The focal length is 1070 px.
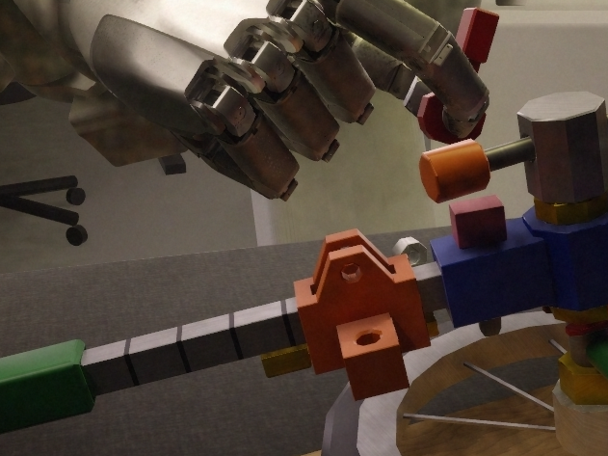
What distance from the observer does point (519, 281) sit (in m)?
0.386

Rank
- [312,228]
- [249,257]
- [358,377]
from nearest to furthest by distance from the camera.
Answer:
[358,377] < [249,257] < [312,228]

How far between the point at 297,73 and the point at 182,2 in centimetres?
5.1

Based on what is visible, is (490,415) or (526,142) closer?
(526,142)

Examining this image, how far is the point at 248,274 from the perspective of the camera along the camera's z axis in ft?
2.510

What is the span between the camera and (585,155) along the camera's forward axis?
368mm

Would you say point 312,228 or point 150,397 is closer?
point 150,397

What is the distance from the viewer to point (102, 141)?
20.18 inches

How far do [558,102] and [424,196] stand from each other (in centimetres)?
56.9

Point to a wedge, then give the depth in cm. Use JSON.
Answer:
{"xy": [476, 217], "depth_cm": 38.2}

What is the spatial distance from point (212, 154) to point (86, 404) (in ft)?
0.393

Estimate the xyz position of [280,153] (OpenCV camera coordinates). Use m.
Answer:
(-0.009, -0.030, 0.427)

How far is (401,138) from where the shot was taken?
37.38 inches

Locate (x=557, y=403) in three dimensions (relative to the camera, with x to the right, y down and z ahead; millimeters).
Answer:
(99, 69, 419)

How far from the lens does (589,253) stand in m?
0.378

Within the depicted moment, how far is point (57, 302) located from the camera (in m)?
0.730

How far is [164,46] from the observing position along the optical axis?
0.405 metres

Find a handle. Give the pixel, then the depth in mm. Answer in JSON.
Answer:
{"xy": [36, 382], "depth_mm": 390}

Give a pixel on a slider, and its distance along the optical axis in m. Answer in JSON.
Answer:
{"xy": [371, 304], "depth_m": 0.387}

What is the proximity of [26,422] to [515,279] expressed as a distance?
0.187 meters

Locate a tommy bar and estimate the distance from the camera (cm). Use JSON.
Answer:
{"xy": [473, 170], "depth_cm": 36.5}
